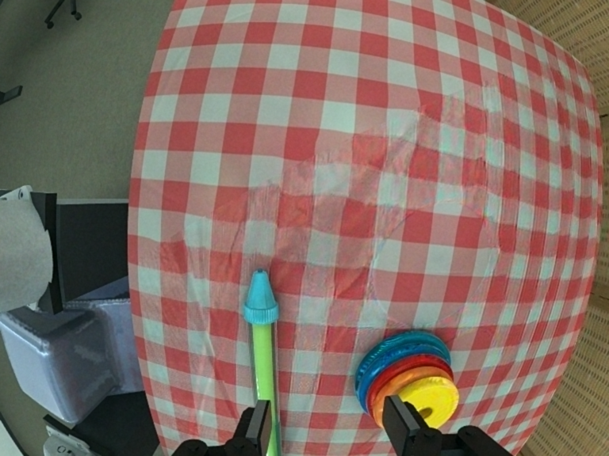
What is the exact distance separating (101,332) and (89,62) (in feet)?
4.602

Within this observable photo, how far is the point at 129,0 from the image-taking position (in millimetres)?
851

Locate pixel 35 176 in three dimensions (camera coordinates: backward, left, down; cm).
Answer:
(-93.9, 153.4, -29.1)

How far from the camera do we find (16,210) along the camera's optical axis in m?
0.196

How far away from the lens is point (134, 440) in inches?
14.66

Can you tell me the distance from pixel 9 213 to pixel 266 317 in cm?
35.2

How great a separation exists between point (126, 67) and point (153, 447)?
1.474 meters

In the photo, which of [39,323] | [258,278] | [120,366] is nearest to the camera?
[258,278]

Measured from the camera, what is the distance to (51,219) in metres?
0.243

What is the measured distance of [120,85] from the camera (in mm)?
905

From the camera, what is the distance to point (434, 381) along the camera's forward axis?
0.191 metres

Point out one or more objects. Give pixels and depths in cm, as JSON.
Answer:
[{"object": "red ring disc", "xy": [396, 367], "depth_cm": 21.9}, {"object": "toy pump", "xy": [262, 365], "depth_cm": 23.1}, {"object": "blue ring disc", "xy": [430, 349], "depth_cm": 23.1}]

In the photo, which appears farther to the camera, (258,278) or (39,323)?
(39,323)

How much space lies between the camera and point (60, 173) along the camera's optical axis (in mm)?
939

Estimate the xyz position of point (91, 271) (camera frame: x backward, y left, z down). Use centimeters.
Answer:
(-32.4, 33.8, 7.0)

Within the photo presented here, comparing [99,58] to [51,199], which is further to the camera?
[99,58]

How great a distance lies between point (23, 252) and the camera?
0.194 meters

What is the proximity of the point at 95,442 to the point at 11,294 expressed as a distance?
40.1 centimetres
